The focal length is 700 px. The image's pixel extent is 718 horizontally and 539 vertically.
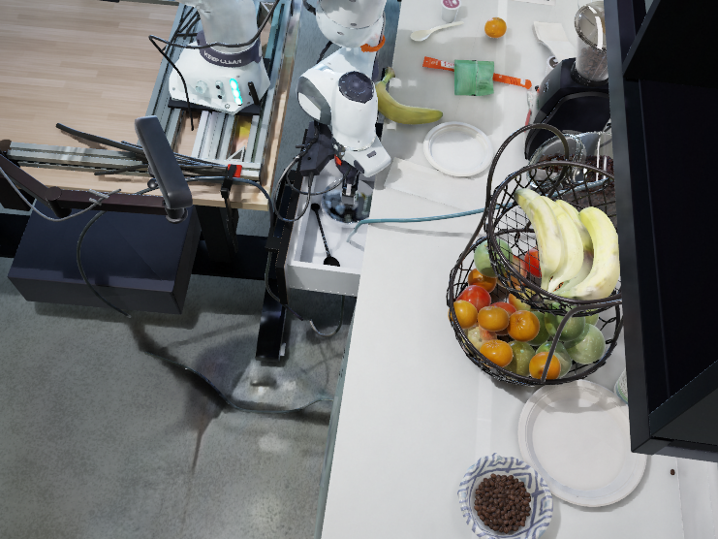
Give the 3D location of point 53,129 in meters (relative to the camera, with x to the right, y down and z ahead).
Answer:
(-0.678, -0.311, 1.564)

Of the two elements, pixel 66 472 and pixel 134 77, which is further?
pixel 66 472

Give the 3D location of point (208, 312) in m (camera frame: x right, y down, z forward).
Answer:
(-0.485, 0.139, 2.268)

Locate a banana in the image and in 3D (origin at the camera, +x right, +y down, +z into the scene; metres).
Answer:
(395, 111), at (0.081, -0.346, 1.543)

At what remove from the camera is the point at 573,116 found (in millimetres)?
1383

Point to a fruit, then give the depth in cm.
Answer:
(495,314), 120.5 cm

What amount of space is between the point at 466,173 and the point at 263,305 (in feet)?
3.098

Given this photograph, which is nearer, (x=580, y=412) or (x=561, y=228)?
(x=561, y=228)

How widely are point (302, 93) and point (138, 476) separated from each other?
48.91 inches

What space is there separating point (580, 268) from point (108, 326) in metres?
1.651

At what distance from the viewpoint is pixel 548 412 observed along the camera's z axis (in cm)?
124.4

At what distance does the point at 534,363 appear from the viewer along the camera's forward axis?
1184 millimetres

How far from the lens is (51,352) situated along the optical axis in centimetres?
218.1

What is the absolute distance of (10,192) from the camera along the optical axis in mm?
1514

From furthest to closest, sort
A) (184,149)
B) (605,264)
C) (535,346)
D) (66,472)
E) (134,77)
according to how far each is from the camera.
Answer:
(66,472) → (134,77) → (184,149) → (535,346) → (605,264)

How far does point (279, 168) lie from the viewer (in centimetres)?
256.8

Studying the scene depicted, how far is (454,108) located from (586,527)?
3.024 feet

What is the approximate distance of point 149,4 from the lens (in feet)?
5.824

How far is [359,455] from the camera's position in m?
1.196
